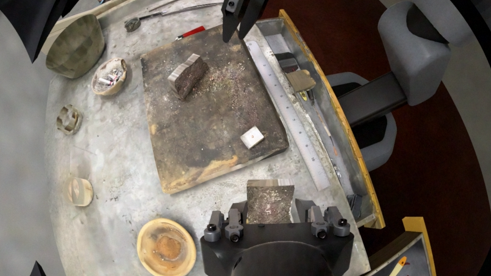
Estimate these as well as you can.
Give the lateral move that would center the gripper on the steel ruler at (308, 152).
=> 6.6 cm right
How far does the hand have to reach forward to get level with the ashtray bowl at (120, 64)?
=> 13.6 cm
Do I correct left or right to get aligned with the cream-yellow bowl at (163, 235)?
=> left
How much does the wrist need to advance for the fingertips to be even with the steel ruler at (308, 152)?
=> 12.1 cm
